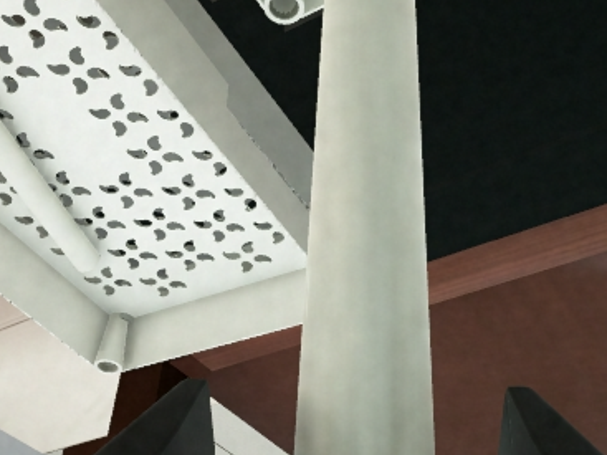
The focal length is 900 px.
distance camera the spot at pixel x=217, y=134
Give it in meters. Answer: ~0.446 meters.
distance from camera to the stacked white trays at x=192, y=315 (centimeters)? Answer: ~60.1 centimeters.
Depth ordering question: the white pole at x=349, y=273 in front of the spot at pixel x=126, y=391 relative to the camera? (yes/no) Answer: Yes.
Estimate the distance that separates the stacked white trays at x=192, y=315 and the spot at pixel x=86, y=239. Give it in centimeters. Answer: ~9.1 centimeters.
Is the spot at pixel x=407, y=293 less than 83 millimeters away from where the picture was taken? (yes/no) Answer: No.
